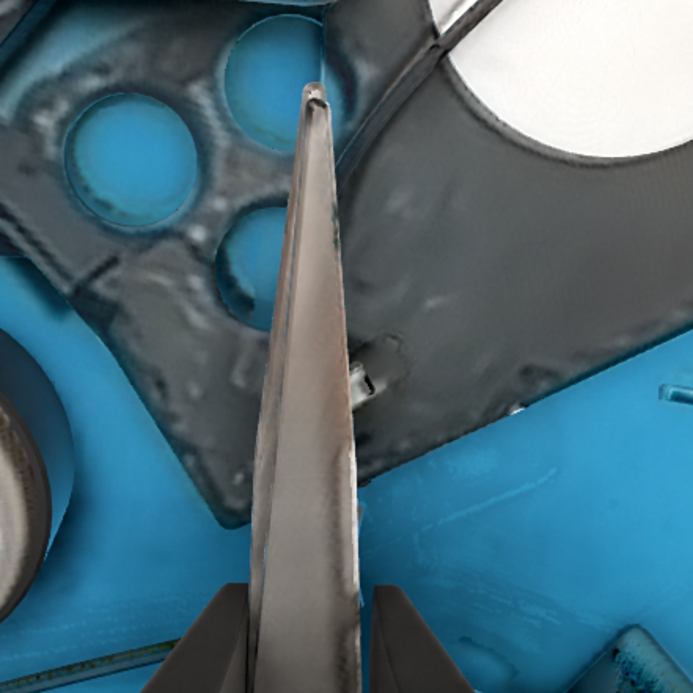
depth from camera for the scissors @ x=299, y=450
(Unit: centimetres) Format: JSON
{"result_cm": 9.5}
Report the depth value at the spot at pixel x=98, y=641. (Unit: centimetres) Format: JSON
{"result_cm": 15.2}
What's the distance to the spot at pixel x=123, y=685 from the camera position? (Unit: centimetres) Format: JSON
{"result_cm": 15.4}
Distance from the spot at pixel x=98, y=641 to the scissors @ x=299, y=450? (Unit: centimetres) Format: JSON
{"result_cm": 7.7}
